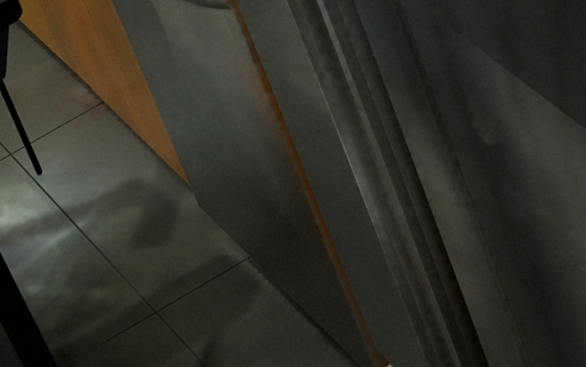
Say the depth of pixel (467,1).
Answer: 2.05 meters
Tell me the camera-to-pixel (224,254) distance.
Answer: 4.36 meters
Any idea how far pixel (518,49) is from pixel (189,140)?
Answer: 2.10 meters
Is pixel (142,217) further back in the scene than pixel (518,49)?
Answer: yes
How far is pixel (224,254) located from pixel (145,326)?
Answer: 0.18 meters
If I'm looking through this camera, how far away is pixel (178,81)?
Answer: 3.93 meters
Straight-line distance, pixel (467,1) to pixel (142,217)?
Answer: 2.49 meters
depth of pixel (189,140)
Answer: 4.07 meters
